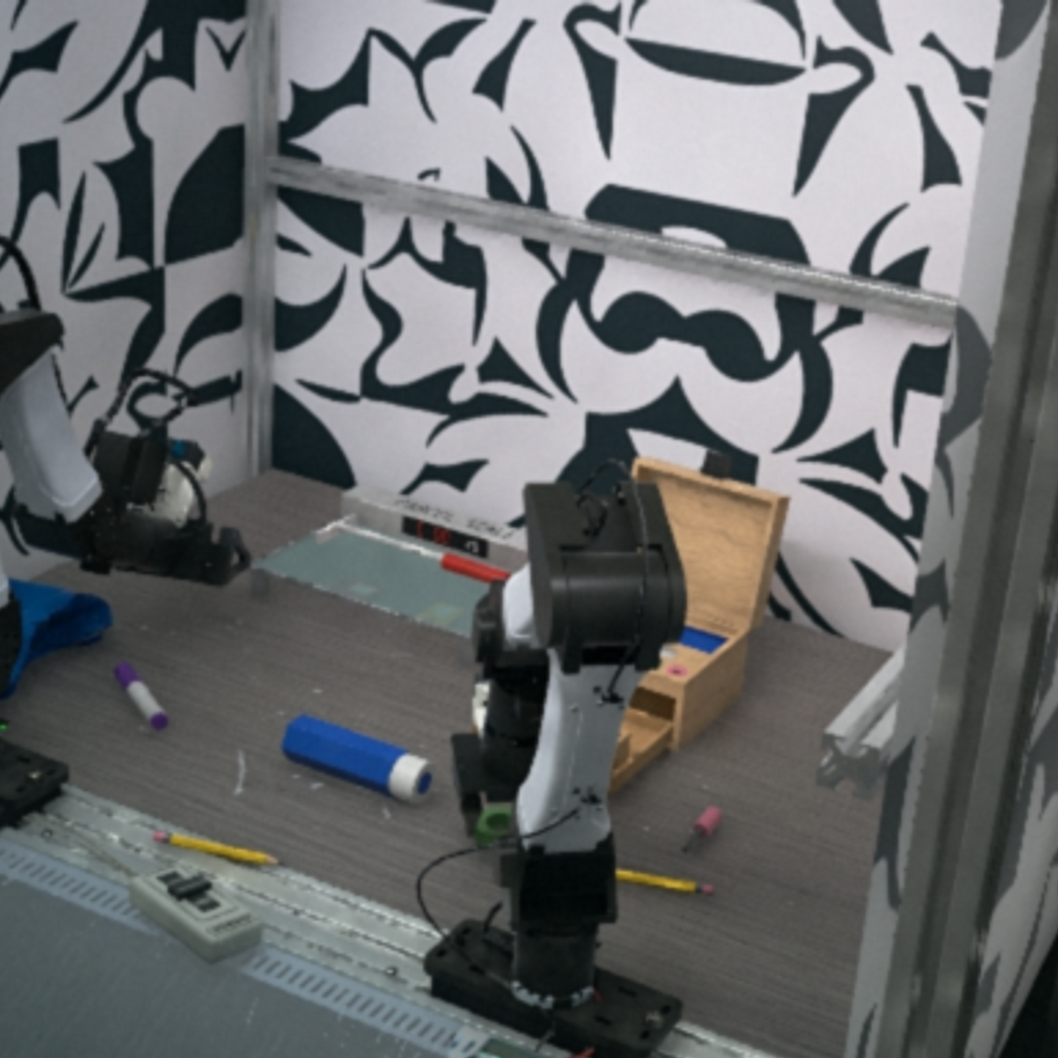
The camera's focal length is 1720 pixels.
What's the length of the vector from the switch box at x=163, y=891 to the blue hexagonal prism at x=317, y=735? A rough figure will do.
It comes to 0.3 m.
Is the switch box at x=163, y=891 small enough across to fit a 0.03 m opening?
No.
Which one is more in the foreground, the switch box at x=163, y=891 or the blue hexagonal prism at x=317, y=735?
The switch box is closer to the camera.
